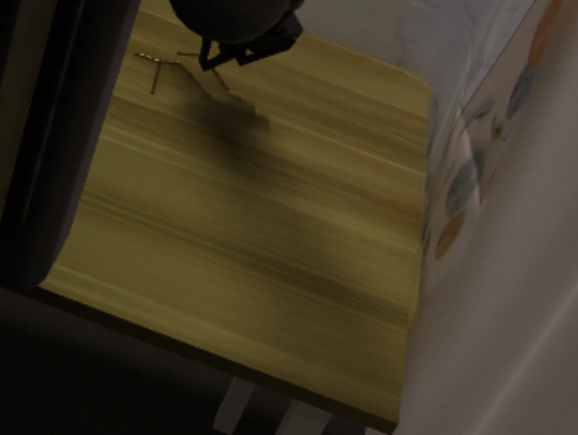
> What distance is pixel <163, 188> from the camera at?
~49 inches
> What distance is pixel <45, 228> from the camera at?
~32 inches
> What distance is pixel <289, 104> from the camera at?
~58 inches
